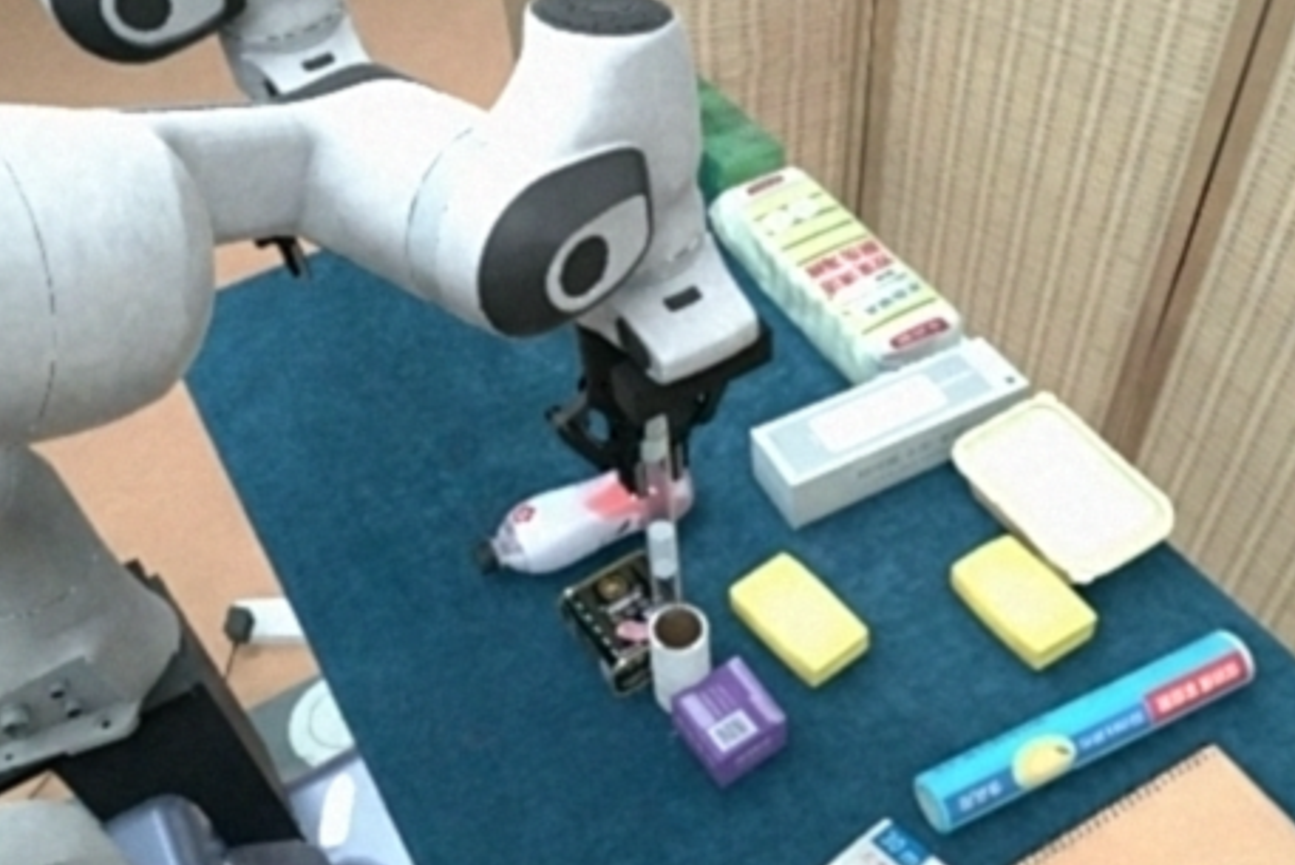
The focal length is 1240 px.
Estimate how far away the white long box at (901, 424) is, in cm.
119.1
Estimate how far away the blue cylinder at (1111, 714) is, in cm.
101.1
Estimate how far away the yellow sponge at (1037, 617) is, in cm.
102.7
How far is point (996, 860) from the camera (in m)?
0.947
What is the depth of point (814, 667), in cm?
102.6
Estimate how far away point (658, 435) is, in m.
0.802
